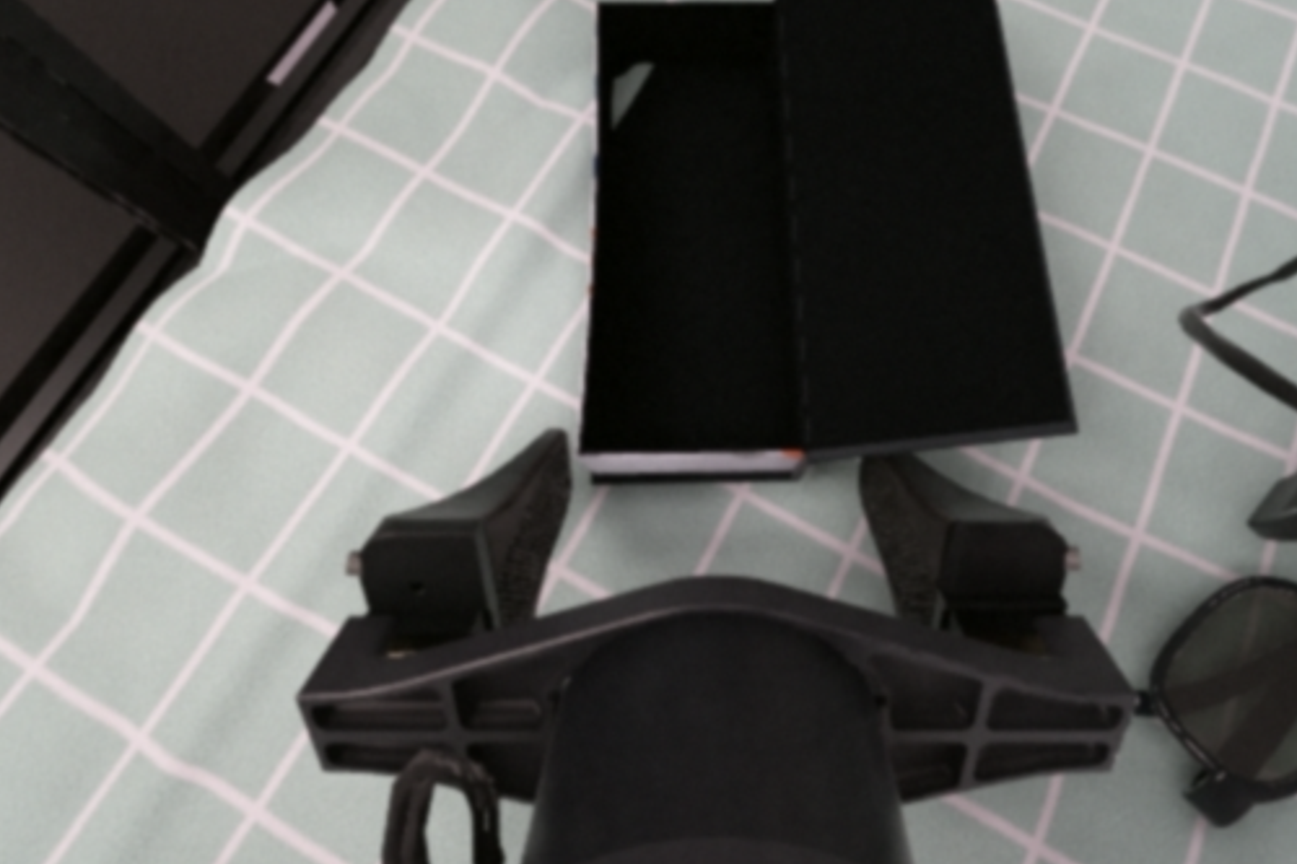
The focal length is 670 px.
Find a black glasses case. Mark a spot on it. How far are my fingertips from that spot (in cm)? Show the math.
Where the fingertips would meet: at (715, 461), depth ≈ 20.2 cm
Black glasses case: at (753, 245), depth ≈ 23.7 cm
Ahead = object depth − fingertip depth = 23.7 − 20.2 = 3.5 cm
Right of the fingertips ≈ 1.4 cm
Down from the fingertips ≈ -7.2 cm
Straight-line distance = √(ahead² + right² + down²) = √(3.5² + 1.4² + (-7.2)²) = 8.1 cm
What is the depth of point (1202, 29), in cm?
27.5
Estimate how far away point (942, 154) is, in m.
0.187
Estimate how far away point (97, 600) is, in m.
0.198
